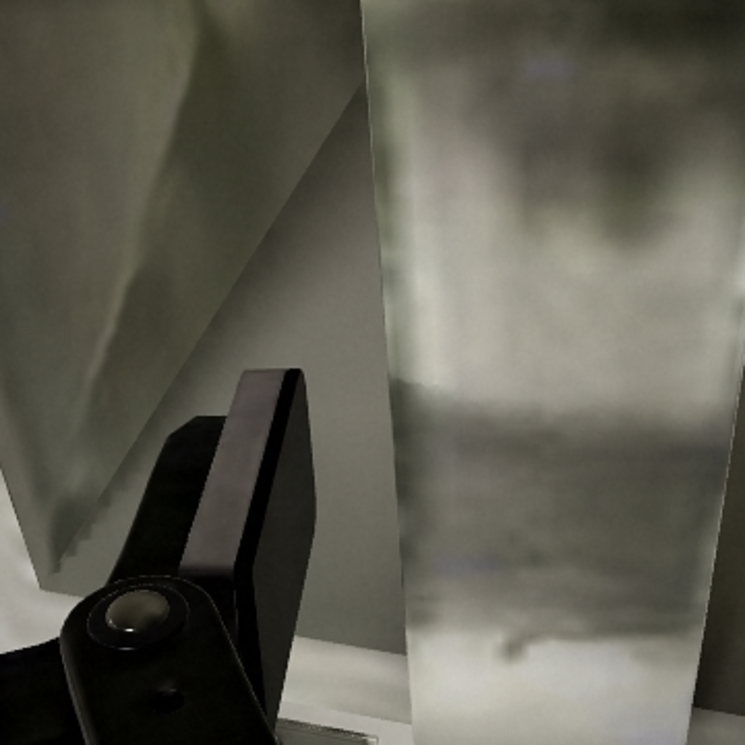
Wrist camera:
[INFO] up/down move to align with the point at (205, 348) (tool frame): 5 centimetres down
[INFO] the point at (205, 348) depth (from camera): 27 centimetres
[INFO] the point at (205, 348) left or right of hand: left
